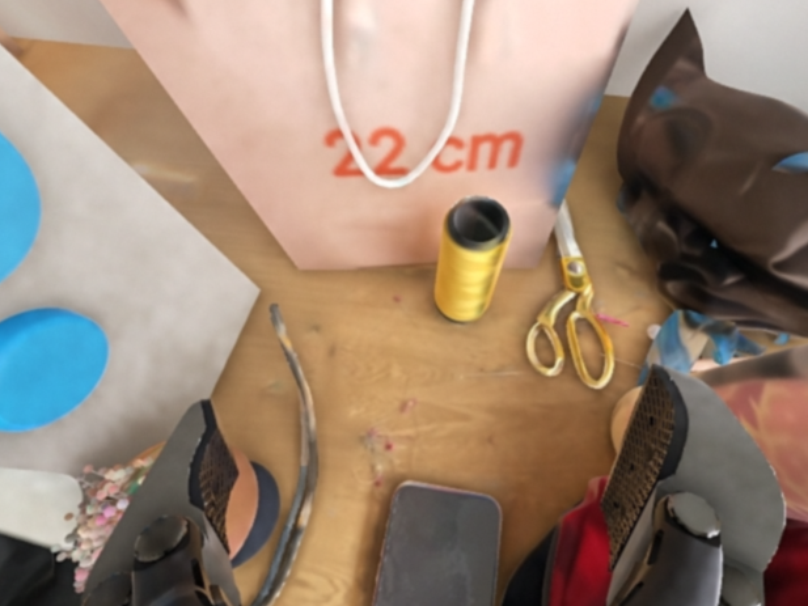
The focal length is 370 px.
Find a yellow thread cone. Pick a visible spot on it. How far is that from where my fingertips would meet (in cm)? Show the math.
Where the fingertips would meet: at (428, 372), depth ≈ 12.9 cm
Yellow thread cone: at (464, 263), depth ≈ 23.2 cm
Ahead = object depth − fingertip depth = 23.2 − 12.9 = 10.3 cm
Right of the fingertips ≈ 1.9 cm
Down from the fingertips ≈ -4.2 cm
Straight-line distance = √(ahead² + right² + down²) = √(10.3² + 1.9² + (-4.2)²) = 11.3 cm
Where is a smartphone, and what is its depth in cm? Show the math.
Pixel: (431, 575)
Opposite edges: (377, 575), (494, 597)
Span in pixels = √((494 − 377)² + (597 − 575)²) = 119 px
Real span ≈ 7.9 cm
Distance = focal length × real span ÷ span in pixels = 370 × 7.9 ÷ 119 = 24.6 cm
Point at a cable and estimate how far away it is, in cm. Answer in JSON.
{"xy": [304, 440], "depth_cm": 28.4}
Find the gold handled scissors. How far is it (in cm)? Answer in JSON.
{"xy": [575, 276], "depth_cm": 34.3}
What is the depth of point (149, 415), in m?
0.238
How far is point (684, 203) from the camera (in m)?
0.321
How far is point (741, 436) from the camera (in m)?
0.074
